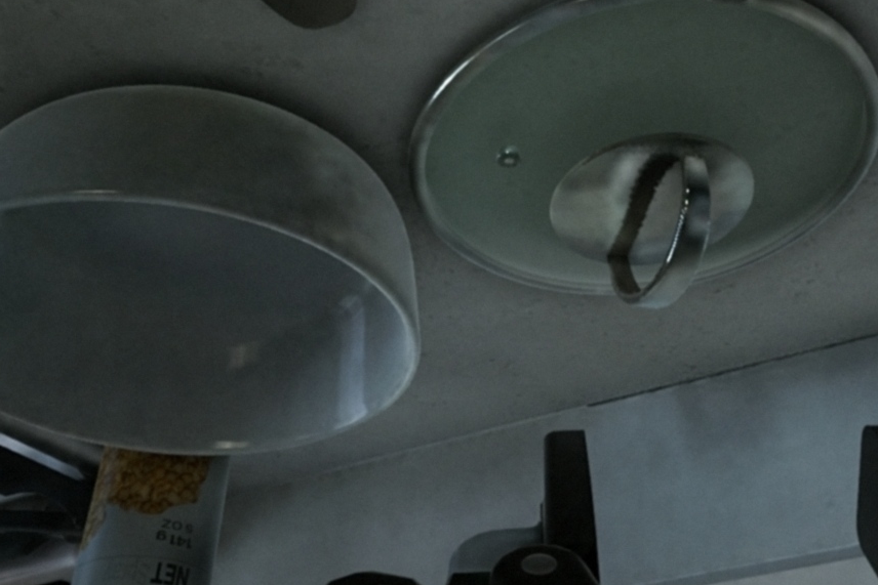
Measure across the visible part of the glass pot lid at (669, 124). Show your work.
Real size: about 17.4 cm
Edges: (439, 235), (853, 37)
Size in pixels = sqrt((853 - 439)^2 + (235 - 37)^2) = 459 px
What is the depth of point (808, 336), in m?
0.50
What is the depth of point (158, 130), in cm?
30.3
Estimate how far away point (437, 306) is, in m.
0.46
